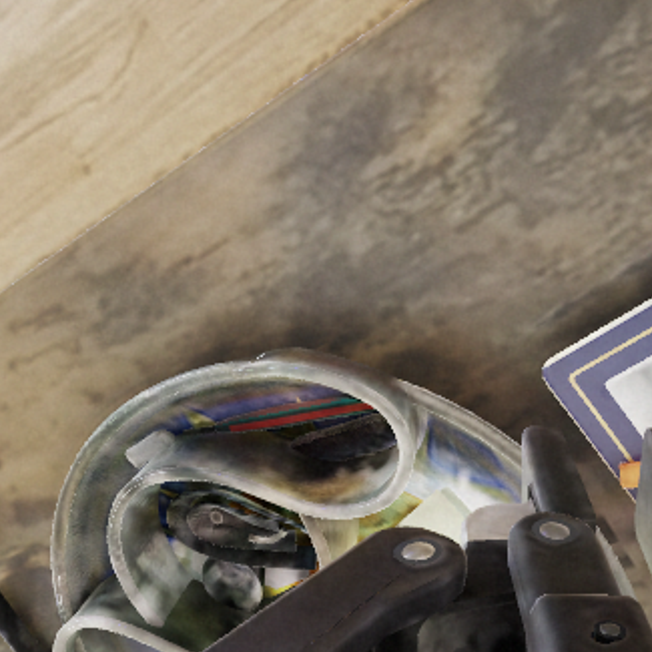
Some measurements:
lateral and vertical TCP move to the surface at <293, 99> - 82 mm left / 56 mm up
the surface at <384, 157> lateral offset from the fingertips - 49 mm left
